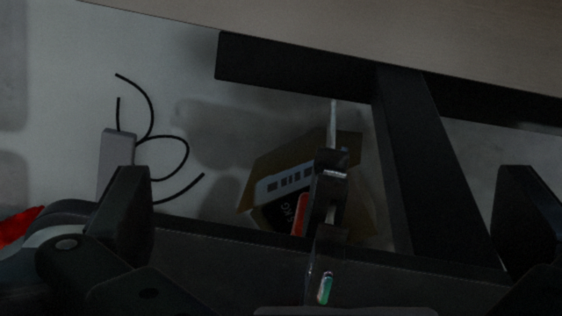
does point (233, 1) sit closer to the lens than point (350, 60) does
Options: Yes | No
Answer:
Yes
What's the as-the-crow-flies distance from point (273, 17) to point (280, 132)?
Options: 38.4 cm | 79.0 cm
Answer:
79.0 cm
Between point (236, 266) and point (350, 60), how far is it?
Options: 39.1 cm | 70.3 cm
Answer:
70.3 cm
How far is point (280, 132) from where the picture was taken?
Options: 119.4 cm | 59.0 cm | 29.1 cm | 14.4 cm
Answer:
119.4 cm
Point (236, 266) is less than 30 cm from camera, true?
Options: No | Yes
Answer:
No
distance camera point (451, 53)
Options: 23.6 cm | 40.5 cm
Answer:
40.5 cm
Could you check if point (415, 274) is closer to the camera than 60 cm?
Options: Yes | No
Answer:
Yes
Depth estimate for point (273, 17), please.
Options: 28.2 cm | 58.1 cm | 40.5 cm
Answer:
40.5 cm
